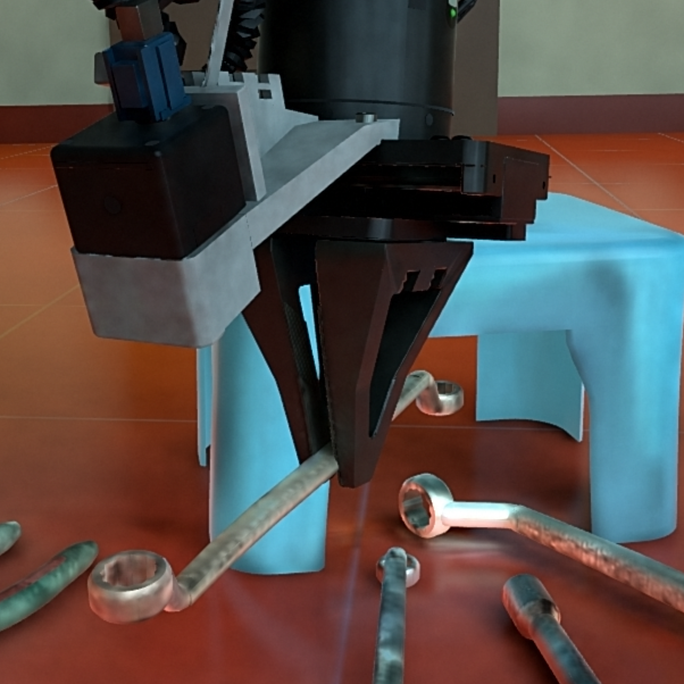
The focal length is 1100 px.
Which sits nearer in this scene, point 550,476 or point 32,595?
point 32,595

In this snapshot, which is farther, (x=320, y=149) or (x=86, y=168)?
(x=320, y=149)

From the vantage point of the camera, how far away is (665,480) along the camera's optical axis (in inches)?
19.68

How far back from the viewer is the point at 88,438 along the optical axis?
0.64 m

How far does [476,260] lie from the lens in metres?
0.45

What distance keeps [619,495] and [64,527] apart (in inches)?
10.05

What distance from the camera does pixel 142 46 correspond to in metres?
0.22

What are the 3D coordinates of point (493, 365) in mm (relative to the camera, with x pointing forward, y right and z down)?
(656, 89, 14)

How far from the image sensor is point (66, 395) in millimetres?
715

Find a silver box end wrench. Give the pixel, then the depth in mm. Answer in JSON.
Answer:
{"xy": [144, 577], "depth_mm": 245}

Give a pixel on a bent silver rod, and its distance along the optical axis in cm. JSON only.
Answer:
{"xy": [656, 576], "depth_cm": 43.2}

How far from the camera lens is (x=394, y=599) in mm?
404

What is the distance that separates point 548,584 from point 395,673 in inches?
4.69

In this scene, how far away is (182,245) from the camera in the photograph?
0.22m

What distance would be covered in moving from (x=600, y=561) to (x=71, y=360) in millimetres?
465

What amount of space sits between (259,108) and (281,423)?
0.21 m

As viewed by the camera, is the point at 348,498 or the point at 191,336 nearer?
the point at 191,336

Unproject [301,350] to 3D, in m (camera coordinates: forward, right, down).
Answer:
(0.311, -0.011, 0.002)

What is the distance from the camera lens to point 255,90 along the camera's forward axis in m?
0.26
